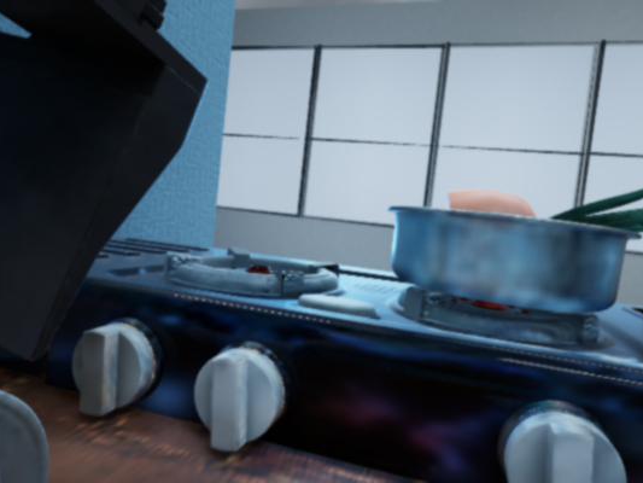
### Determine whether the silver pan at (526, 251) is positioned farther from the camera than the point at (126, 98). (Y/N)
Y

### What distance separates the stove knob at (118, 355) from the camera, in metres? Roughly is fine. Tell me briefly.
Approximately 0.15 m.

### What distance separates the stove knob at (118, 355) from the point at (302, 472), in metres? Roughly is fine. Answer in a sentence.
I get 0.07 m.

